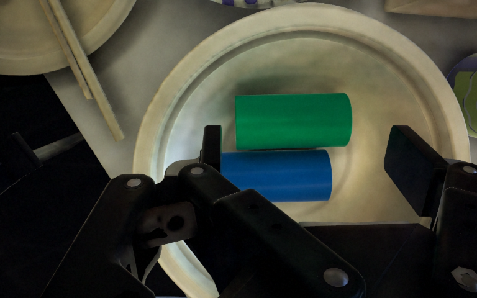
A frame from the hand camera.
Q1. How far should the jaws open to grab the green block @ (268,114)?
A1. Something like 29 mm.

Q2. What would a ruler say the green block @ (268,114) is, lengthwise?
A2. I'd guess 59 mm.

Q3. What distance separates the green block @ (268,114) from the camera?
A3. Approximately 188 mm.

